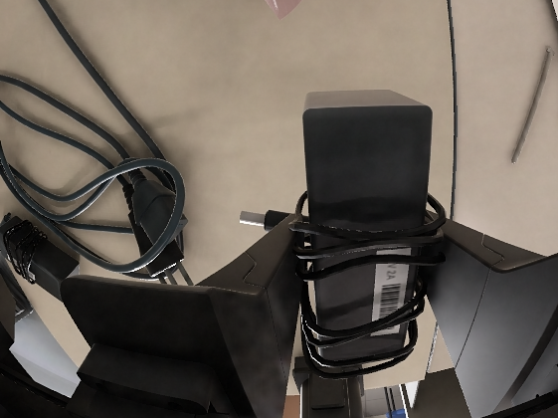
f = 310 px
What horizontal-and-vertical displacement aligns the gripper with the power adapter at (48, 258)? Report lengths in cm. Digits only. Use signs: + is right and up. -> [-25.2, -8.7]
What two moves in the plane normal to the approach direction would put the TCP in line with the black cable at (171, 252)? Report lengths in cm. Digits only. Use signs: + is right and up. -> [-10.6, -5.7]
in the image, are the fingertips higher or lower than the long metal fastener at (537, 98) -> Lower
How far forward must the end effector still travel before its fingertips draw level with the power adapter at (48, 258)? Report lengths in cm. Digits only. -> 6.7
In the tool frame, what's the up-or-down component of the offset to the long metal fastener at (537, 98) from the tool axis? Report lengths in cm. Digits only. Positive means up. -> +4.3
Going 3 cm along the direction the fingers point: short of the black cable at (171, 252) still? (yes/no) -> Yes
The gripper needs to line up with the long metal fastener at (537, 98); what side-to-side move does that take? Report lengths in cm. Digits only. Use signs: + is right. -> +14.2
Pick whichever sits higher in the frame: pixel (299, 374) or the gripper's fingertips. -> The gripper's fingertips
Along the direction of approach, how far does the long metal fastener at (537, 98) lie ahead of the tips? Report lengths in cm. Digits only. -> 8.5
